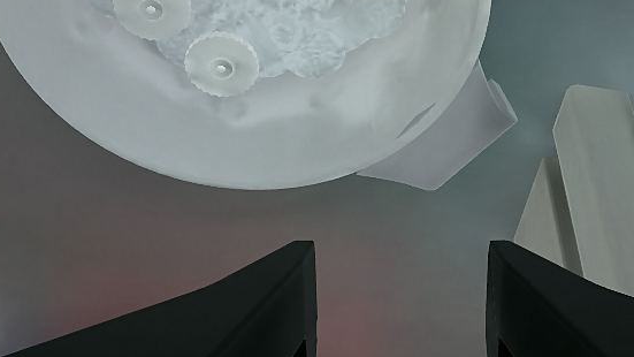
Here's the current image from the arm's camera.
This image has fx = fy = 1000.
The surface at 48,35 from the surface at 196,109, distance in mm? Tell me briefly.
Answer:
That's roughly 36 mm.
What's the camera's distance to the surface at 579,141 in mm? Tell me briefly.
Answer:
Approximately 239 mm.
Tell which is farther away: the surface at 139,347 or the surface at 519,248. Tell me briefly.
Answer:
The more distant is the surface at 519,248.
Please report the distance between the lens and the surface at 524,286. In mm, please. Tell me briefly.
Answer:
About 99 mm.
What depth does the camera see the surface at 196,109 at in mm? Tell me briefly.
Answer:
I'd estimate 223 mm.
